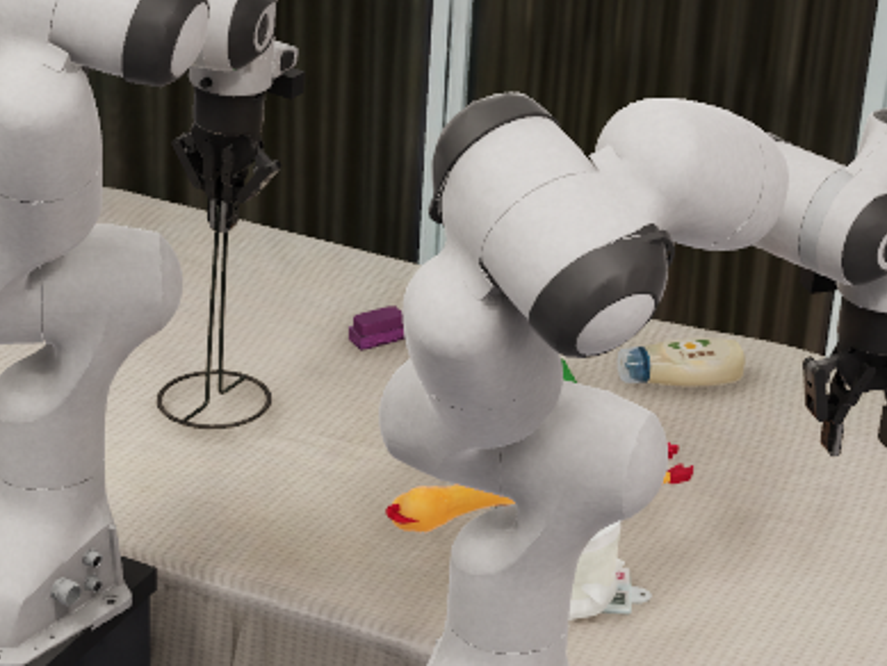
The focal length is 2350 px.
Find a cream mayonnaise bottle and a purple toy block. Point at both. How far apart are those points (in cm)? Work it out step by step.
Cream mayonnaise bottle: at (696, 359), depth ≈ 280.8 cm
Purple toy block: at (365, 334), depth ≈ 283.3 cm
Difference across the image ≈ 39.8 cm
Depth difference = 283.3 - 280.8 = 2.5 cm
Distance = sqrt(difference across the image^2 + depth difference^2) = sqrt(39.8^2 + 2.5^2) = 39.9 cm
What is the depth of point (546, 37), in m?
3.149
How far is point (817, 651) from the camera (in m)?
2.382
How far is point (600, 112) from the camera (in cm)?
316.9
